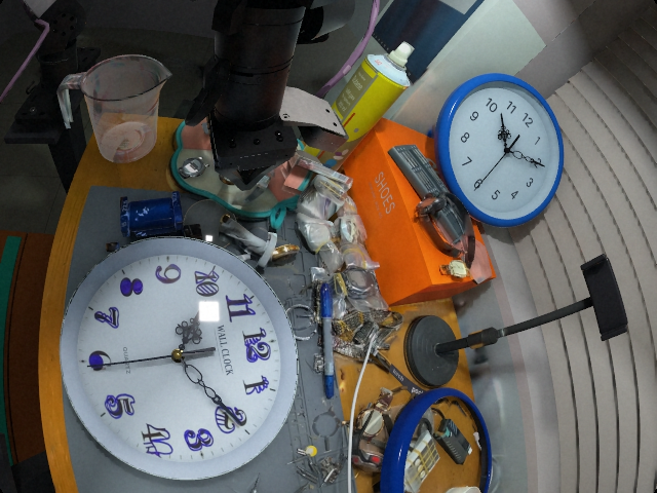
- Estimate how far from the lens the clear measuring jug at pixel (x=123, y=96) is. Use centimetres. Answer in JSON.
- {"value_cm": 27.5}
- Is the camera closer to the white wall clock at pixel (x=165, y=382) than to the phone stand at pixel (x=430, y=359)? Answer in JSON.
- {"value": true}
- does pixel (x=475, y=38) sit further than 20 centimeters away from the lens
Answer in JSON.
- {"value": true}
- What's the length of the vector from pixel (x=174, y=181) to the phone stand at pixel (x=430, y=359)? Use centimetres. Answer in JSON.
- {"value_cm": 42.6}
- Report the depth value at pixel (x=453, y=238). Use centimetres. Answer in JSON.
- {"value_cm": 34.0}
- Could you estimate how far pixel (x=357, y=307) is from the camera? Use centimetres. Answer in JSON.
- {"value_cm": 34.6}
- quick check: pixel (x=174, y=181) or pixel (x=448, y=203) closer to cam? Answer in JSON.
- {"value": "pixel (x=174, y=181)"}
